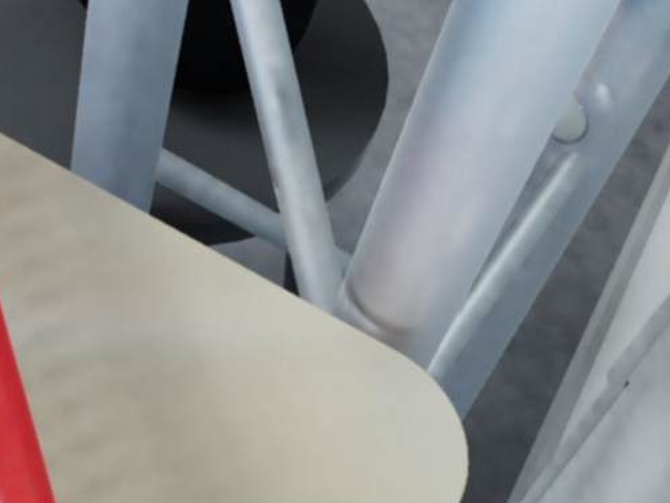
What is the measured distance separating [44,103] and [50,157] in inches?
1.84

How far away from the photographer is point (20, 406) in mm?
389

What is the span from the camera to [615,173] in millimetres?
1680

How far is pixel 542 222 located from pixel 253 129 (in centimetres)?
21.6

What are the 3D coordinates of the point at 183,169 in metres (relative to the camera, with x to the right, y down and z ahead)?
(-0.089, -0.048, 0.772)

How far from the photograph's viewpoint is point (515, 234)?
80.0 centimetres

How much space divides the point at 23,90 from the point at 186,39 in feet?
0.43

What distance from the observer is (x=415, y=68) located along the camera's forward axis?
1.71 meters

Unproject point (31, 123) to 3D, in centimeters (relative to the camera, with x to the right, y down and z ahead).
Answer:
(-19.8, -8.4, 85.8)

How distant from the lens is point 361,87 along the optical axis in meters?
0.95

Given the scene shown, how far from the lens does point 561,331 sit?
1.50 meters

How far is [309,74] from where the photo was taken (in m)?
0.94

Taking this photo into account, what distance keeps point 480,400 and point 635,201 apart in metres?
0.39

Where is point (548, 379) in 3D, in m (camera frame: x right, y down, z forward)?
(0.235, 0.140, 1.460)

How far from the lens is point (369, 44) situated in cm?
97.7

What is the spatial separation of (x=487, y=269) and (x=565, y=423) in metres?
0.56

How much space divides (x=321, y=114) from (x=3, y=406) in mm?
561

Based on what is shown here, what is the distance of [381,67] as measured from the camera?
96.5 centimetres
